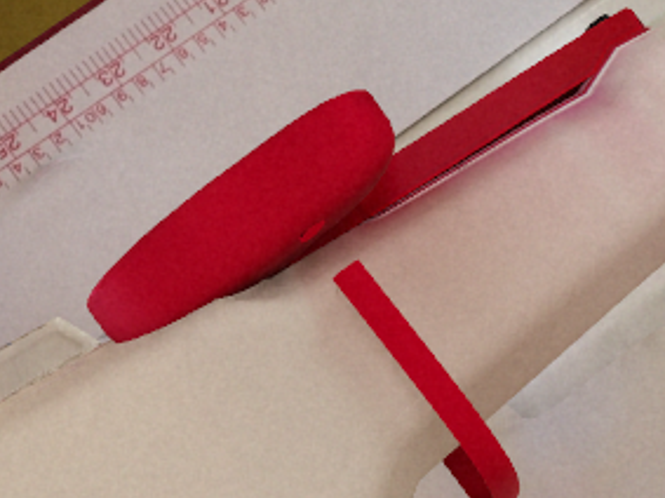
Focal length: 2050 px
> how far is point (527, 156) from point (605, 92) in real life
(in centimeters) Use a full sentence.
The distance separating point (605, 92) and point (527, 156) is roughly 3.4 cm.
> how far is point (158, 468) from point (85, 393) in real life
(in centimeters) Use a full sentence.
The distance separating point (85, 393) and point (158, 468) is roughly 2.9 cm.
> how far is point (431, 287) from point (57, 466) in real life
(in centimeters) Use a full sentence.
The distance separating point (57, 466) and point (431, 287) is roughly 11.1 cm.
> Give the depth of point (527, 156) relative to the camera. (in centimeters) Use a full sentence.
Along the camera's viewing axis, point (527, 156) is 57.0 cm out.
